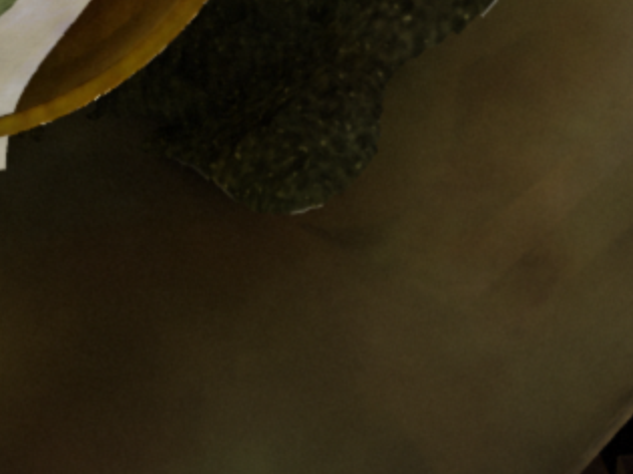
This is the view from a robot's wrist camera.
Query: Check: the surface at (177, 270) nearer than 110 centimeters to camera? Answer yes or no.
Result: Yes.
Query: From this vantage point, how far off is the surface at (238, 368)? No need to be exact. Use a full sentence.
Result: The surface at (238, 368) sits 75 centimeters from the camera.
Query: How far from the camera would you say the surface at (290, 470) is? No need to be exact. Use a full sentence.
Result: The estimated depth of the surface at (290, 470) from the camera is 78 centimeters.
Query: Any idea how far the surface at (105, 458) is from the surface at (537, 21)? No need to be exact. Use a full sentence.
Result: The surface at (105, 458) and the surface at (537, 21) sit about 34 centimeters from each other.
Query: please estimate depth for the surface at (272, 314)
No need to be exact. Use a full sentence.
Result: From where the picture was taken, the surface at (272, 314) is about 74 centimeters away.
